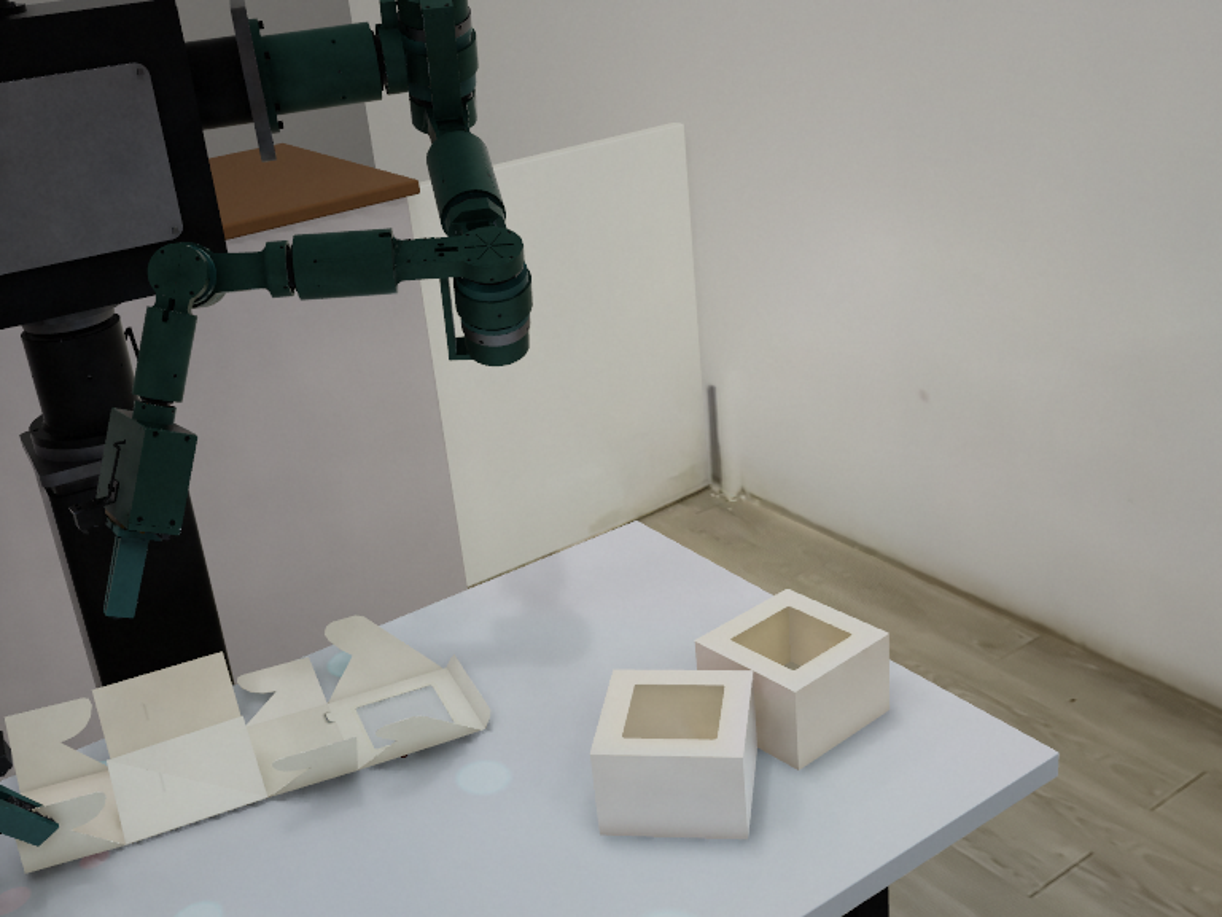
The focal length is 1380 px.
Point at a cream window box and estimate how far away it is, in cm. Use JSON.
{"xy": [839, 666], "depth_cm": 117.8}
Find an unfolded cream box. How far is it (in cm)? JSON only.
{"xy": [411, 701], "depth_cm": 132.6}
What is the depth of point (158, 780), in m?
1.20
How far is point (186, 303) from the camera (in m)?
1.21
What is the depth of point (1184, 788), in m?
2.36
